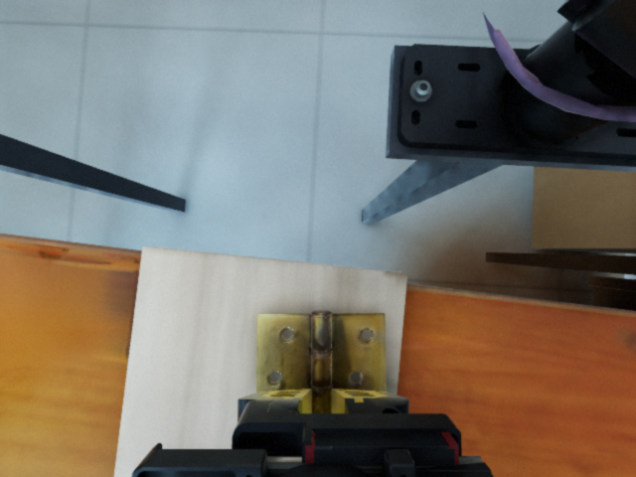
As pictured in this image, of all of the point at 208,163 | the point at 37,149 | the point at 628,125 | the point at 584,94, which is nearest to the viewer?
the point at 584,94

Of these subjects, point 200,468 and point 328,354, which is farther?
point 328,354

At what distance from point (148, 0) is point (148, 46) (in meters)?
0.159

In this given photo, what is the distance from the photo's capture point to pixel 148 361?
0.602 ft

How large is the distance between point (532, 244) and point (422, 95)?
957mm

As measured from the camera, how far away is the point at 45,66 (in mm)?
1010

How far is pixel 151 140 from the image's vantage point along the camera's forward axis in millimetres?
991

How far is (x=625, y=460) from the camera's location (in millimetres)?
218

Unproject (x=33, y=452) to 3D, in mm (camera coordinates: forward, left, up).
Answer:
(216, 207, -156)

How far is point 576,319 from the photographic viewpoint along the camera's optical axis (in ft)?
0.726

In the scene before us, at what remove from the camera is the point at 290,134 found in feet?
3.208

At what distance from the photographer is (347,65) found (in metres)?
0.980

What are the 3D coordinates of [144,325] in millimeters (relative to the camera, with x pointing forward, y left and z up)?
(184, 108, -54)

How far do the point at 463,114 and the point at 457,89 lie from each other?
0.059 ft

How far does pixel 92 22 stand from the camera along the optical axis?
1.010 meters

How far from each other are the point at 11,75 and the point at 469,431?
1.568m

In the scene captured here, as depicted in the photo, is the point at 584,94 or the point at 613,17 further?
the point at 584,94
